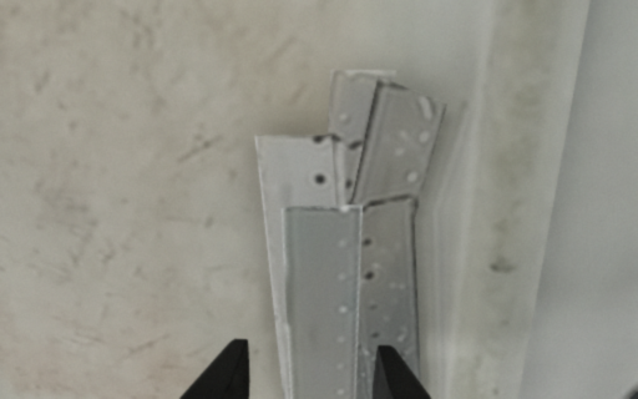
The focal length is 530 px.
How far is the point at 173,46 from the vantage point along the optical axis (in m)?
0.088

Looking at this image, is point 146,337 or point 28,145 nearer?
point 28,145

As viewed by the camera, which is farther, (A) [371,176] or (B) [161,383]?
(B) [161,383]

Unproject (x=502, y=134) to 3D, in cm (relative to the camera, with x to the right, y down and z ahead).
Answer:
(3.2, -1.2, 9.3)

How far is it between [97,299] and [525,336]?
3.67 inches

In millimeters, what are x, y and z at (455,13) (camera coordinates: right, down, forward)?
(22, -30, 85)

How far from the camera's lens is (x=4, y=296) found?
11.6 centimetres

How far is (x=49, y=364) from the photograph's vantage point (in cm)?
12.6

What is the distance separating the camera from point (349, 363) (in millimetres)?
113

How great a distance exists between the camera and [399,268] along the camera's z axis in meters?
0.103

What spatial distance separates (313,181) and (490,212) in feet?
0.114

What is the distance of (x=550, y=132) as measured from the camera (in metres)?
0.092

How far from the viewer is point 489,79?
89mm

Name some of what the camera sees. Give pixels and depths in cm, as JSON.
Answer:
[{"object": "grey metal strip", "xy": [320, 231], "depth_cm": 9.8}]

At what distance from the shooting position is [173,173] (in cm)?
10.0

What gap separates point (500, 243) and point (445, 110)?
1.23 inches

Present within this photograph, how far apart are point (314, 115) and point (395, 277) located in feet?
0.118
